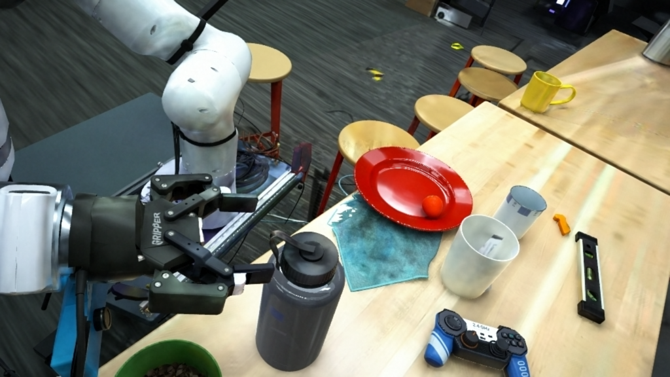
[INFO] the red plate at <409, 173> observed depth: 0.930 m
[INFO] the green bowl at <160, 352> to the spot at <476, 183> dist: 0.748 m
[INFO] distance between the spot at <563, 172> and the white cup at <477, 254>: 0.606 m
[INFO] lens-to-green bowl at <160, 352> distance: 0.497 m
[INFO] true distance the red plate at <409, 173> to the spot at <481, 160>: 0.240 m
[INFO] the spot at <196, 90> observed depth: 0.649 m
